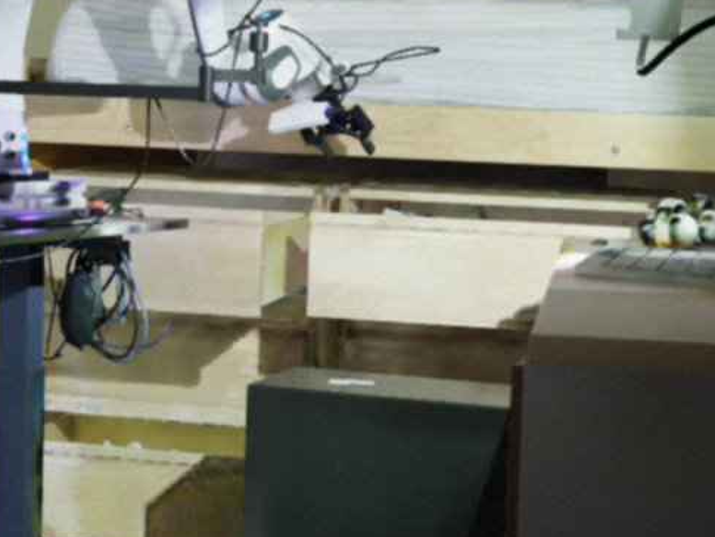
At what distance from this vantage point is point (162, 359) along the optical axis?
4206 millimetres

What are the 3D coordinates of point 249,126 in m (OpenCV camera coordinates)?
(-0.223, -0.295, 4.042)

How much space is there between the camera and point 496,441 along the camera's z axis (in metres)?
3.268

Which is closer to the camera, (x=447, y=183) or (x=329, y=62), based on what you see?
(x=329, y=62)

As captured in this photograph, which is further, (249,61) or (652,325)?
(249,61)

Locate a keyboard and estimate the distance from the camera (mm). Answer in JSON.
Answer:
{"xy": [633, 261], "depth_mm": 2614}

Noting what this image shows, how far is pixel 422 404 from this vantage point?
10.837 feet

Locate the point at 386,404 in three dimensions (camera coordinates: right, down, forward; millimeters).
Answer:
(50, 232, 3323)

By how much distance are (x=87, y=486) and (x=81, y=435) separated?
1.701 ft

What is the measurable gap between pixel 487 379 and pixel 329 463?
75.2 cm

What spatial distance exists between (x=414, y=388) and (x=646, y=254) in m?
0.743

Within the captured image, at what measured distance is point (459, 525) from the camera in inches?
129.96

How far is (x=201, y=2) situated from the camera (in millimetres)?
3568

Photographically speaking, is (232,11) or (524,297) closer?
(524,297)

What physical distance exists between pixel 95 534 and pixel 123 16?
1.079 meters

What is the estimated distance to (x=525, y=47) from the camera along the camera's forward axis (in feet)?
12.752

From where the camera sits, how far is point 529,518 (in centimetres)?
207.0

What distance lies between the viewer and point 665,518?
2.022m
